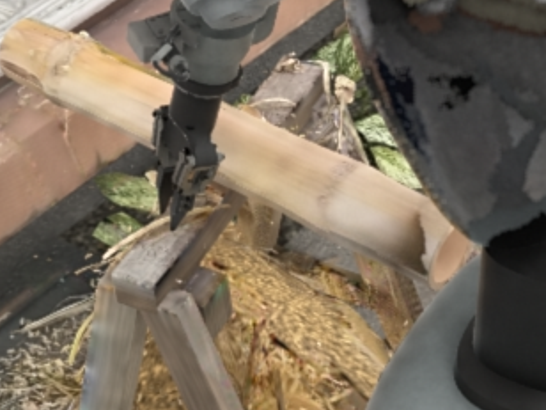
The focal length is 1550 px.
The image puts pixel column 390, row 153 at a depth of 7.6 feet.
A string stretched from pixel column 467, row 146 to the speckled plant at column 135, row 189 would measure 4.6 feet.
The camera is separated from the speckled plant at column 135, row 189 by 7.2 feet.
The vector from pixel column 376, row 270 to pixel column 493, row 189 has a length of 3.6 feet.
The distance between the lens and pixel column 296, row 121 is 5.7 feet.
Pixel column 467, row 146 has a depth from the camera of 2.7 feet.
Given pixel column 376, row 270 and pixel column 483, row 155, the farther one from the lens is pixel column 376, row 270.
